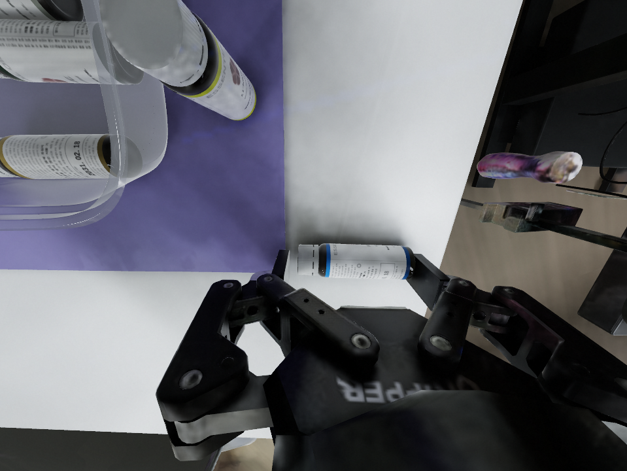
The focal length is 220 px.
Question: Out of the surface at <198, 447> and the small bottle at <365, 261>, which is closer in?
A. the surface at <198, 447>
B. the small bottle at <365, 261>
Answer: A

Question: Of the two, the surface at <86, 162> and the surface at <499, 273>, which one is farther back?
A. the surface at <86, 162>
B. the surface at <499, 273>
Answer: B

Question: Estimate, in the real 3D scene, the distance from the surface at <611, 317> to the small bottle at <365, 261>.
A. 416 millimeters
B. 213 millimeters
Answer: B

